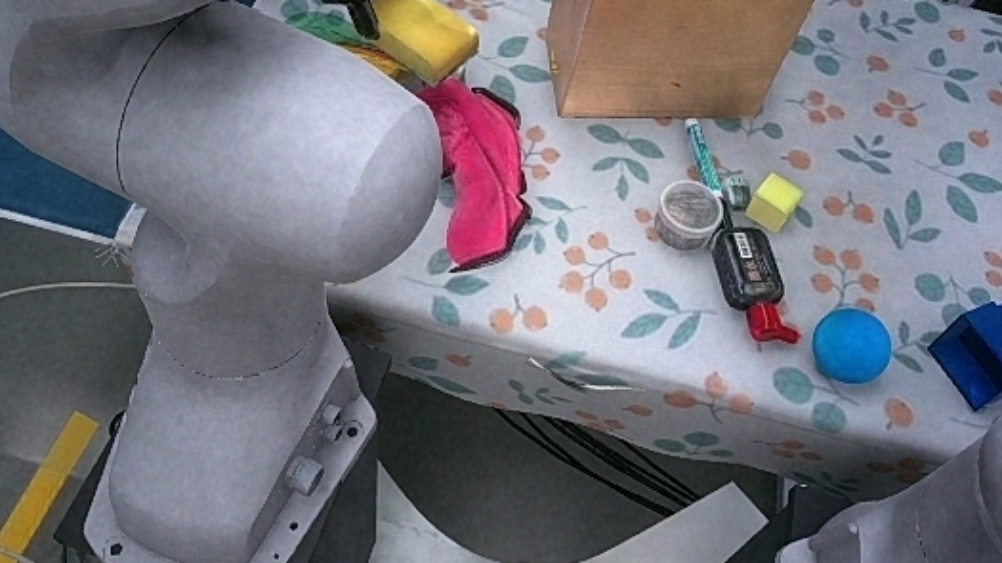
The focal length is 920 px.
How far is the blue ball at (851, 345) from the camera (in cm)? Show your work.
Actual size ≈ 6.1 cm
Opposite edges: (851, 307), (851, 383)
Size in pixels = 383 - 307 = 76 px
Distance = focal length × actual size / size in pixels = 920 × 6.1 / 76 = 73.8 cm
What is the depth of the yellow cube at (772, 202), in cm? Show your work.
Actual size ≈ 4.7 cm
Opposite edges: (759, 223), (787, 181)
Size in pixels = √((787 - 759)² + (223 - 181)²) = 50 px
Distance = focal length × actual size / size in pixels = 920 × 4.7 / 50 = 86.5 cm
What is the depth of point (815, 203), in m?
0.903
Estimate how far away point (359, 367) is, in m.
0.728
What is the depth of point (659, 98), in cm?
92.7
